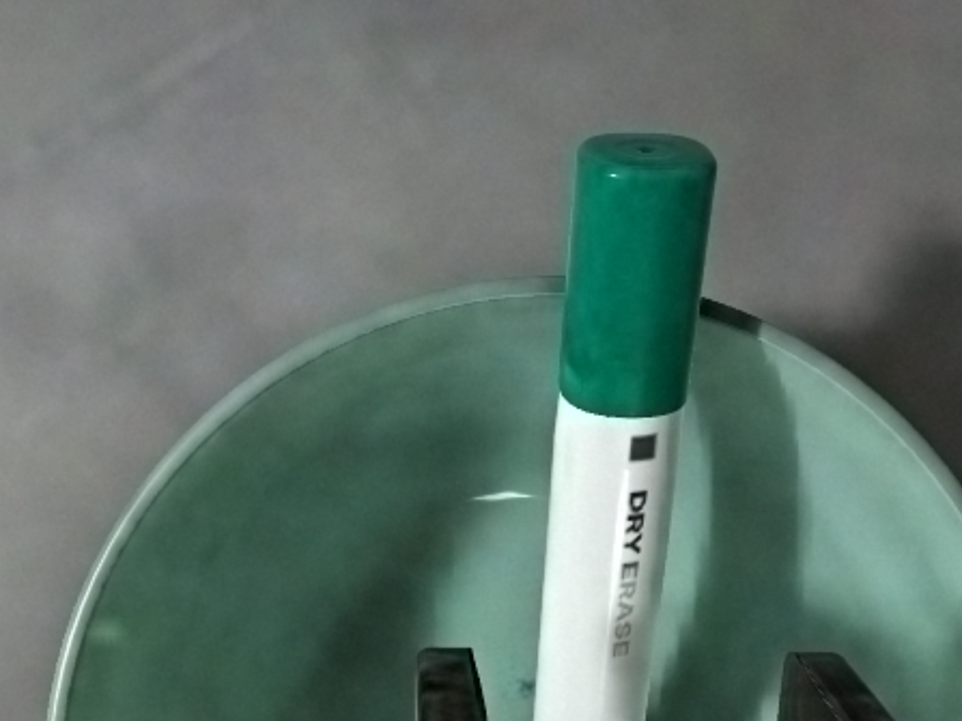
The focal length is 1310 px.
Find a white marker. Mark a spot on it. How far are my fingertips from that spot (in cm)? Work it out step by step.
Where the fingertips would meet: at (621, 705), depth ≈ 17.1 cm
White marker: at (627, 524), depth ≈ 19.1 cm
Forward = object depth - fingertip depth = 19.1 - 17.1 = 2.0 cm
Right of the fingertips ≈ 0.4 cm
Down from the fingertips ≈ -2.3 cm
Straight-line distance = √(forward² + right² + down²) = √(2.0² + 0.4² + (-2.3)²) = 3.1 cm
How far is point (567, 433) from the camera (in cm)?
18.8
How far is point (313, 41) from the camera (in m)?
0.264
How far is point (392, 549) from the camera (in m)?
0.257
